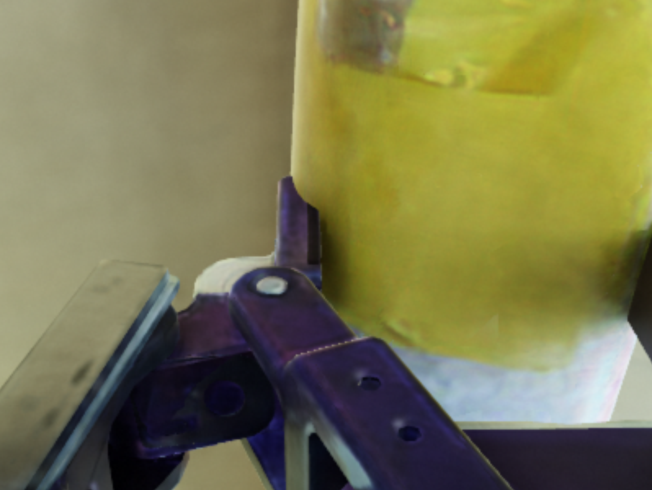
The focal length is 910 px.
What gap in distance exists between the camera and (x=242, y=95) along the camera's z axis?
194 mm

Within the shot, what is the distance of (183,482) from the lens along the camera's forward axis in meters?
0.271

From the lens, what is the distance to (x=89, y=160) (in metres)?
0.193

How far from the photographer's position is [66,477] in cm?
9.2

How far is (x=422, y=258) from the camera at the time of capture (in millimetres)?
150

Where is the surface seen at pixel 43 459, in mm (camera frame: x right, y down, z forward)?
(-28, 21, 88)

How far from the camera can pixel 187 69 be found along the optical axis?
7.34 inches

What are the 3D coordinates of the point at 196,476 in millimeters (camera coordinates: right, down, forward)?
(-39, 69, 270)

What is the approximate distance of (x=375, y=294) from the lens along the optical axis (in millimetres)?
155

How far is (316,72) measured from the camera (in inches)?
5.40

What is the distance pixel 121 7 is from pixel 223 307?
0.074 metres

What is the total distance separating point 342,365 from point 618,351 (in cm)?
8.3

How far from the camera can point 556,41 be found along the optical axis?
12.5cm

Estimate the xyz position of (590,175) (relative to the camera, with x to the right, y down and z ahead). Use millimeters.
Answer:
(40, -10, 139)
